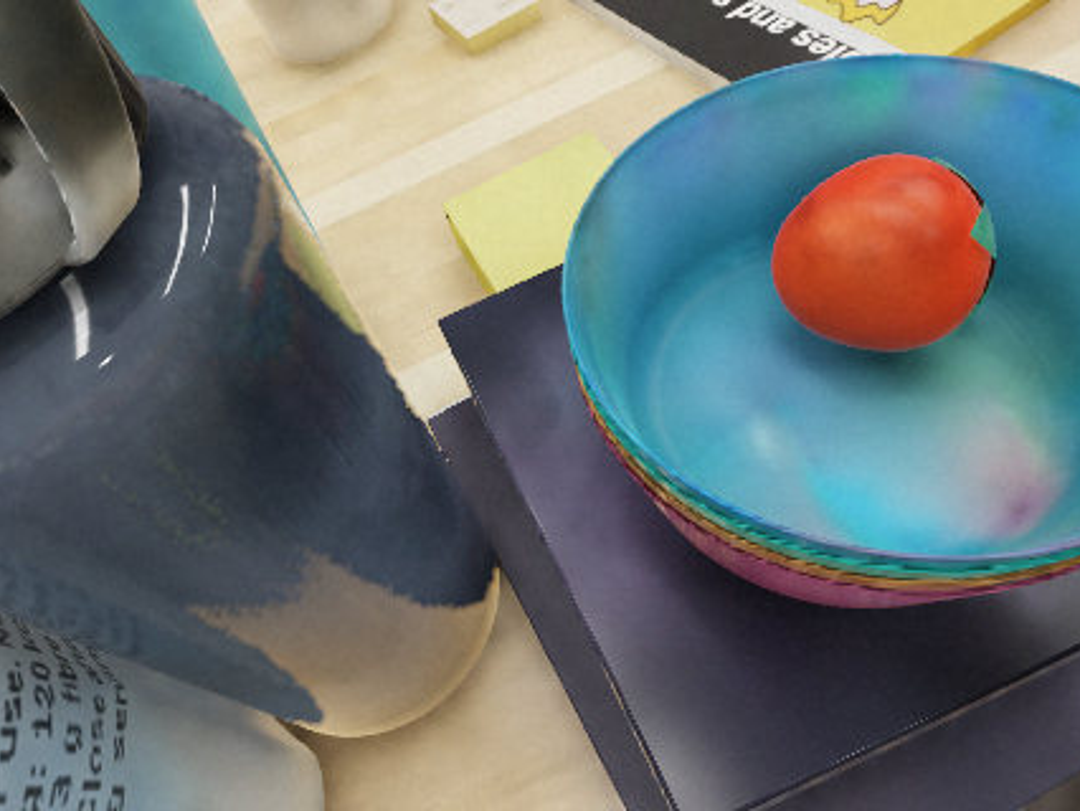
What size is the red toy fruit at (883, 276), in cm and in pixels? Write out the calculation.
True size ~ 4.3 cm
Edge pixels: (883, 155), (883, 352)
Apparent size = 352 - 155 = 197 px
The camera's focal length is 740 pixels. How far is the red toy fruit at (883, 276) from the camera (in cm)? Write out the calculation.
Distance = focal length * true size / apparent size = 740 * 4.3 / 197 = 16.2 cm
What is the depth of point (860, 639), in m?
0.168
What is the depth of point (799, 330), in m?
0.193
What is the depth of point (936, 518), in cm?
16.1
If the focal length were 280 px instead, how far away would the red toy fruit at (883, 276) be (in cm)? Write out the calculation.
Distance = focal length * true size / apparent size = 280 * 4.3 / 197 = 6.1 cm
